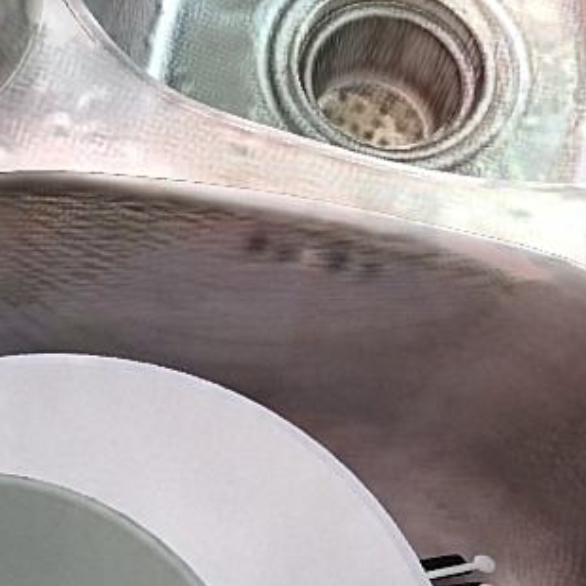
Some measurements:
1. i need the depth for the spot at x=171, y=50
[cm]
It's about 49.5 cm away.
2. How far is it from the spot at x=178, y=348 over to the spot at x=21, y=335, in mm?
52 mm or so.
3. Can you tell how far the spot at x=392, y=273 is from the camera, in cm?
31.0 cm or so.
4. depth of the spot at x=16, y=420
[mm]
About 295 mm from the camera.
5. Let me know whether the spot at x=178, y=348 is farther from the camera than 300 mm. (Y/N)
Y.
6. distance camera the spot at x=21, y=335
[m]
It's about 0.361 m away.
